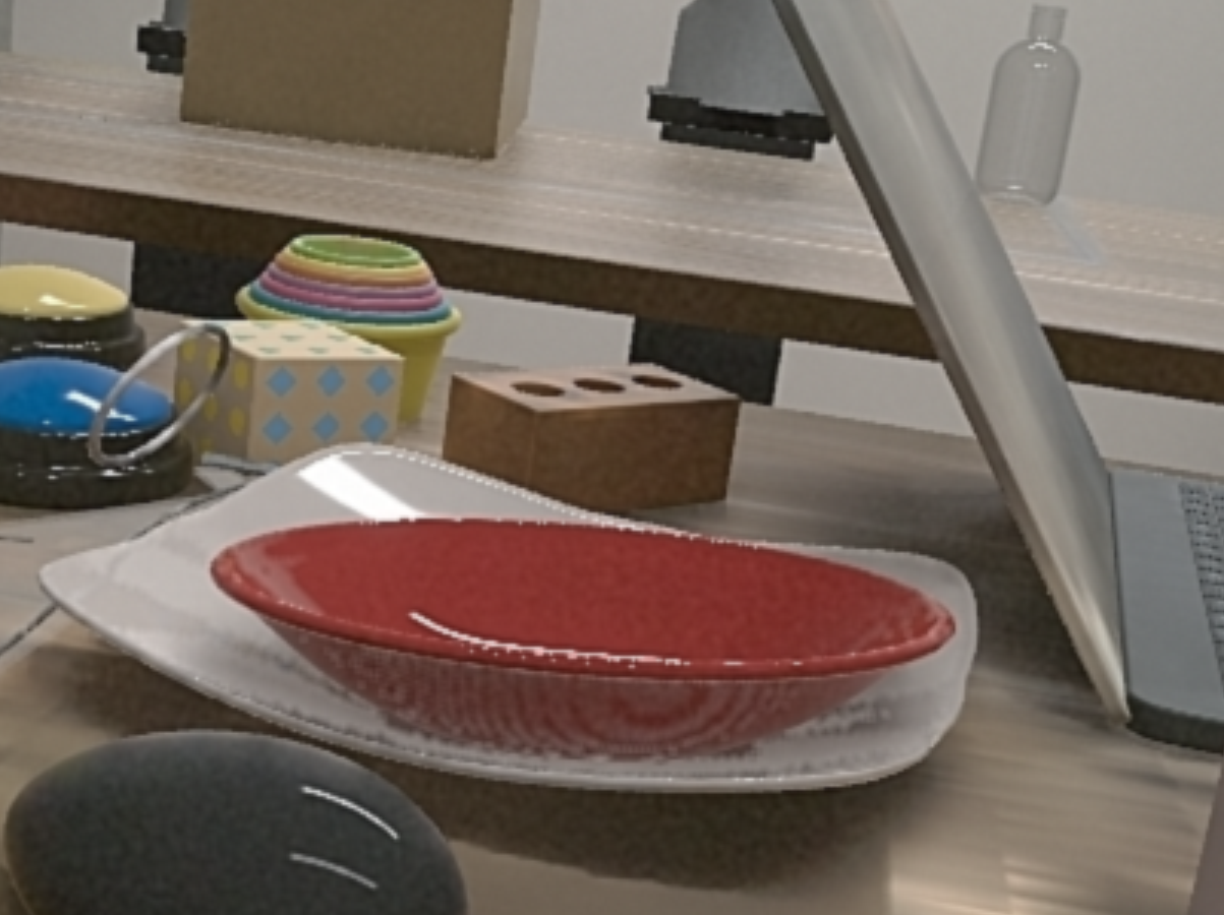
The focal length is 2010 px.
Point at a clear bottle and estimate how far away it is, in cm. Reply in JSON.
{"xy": [1036, 96], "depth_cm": 140.8}
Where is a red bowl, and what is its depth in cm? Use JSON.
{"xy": [523, 605], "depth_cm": 52.9}
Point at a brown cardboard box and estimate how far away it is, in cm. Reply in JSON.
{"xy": [386, 35], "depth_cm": 129.0}
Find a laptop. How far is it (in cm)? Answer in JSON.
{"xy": [1143, 547], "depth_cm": 69.2}
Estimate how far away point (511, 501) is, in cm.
61.4
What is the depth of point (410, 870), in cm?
33.7
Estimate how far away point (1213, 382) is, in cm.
88.4
